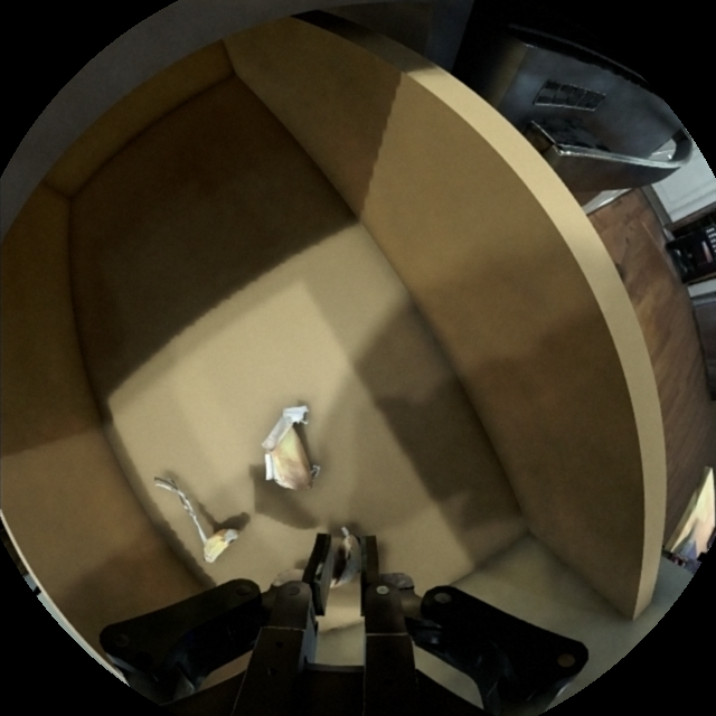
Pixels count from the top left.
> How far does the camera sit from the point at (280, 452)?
approximately 0.117 metres
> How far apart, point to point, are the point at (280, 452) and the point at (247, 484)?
approximately 0.042 metres
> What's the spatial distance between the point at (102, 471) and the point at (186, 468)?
approximately 0.068 metres
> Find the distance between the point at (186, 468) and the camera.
approximately 0.134 metres
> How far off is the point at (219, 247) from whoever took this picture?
approximately 0.140 metres
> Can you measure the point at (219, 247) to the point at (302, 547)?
approximately 0.183 metres
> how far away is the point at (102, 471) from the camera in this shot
approximately 0.114 metres
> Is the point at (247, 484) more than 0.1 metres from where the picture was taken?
yes
